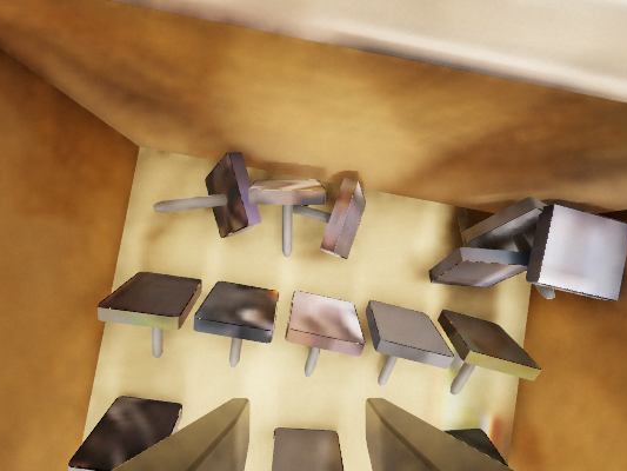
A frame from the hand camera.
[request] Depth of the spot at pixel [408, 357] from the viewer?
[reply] I'd say 2.7 inches.
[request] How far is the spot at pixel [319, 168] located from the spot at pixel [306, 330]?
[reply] Roughly 1.6 inches.
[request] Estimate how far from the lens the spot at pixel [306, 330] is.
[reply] Roughly 2.6 inches from the viewpoint.
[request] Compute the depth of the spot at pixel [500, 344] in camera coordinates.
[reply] About 3.0 inches from the camera.
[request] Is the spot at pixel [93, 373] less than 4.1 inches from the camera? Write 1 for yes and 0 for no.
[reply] 1
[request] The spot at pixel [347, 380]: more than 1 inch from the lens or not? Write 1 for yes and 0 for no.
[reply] 1
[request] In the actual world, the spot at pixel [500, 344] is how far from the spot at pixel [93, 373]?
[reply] Looks like 4.3 inches.
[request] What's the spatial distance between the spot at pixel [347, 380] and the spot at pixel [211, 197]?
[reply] Around 2.5 inches, point to point.
